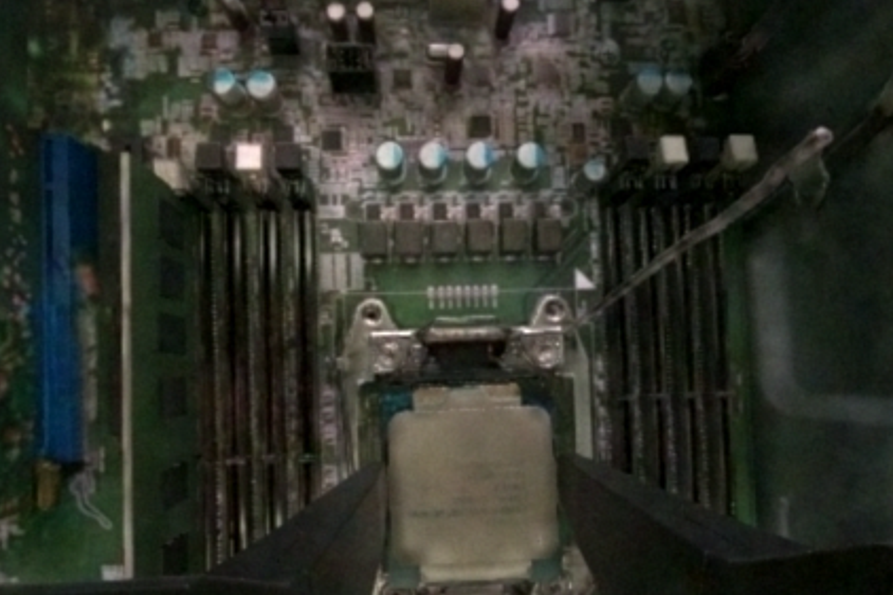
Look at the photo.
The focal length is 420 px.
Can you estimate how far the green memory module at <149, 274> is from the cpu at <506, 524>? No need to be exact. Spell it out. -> Eleven centimetres.
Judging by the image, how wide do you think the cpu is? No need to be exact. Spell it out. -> Four centimetres.
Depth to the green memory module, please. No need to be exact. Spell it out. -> Ten centimetres.
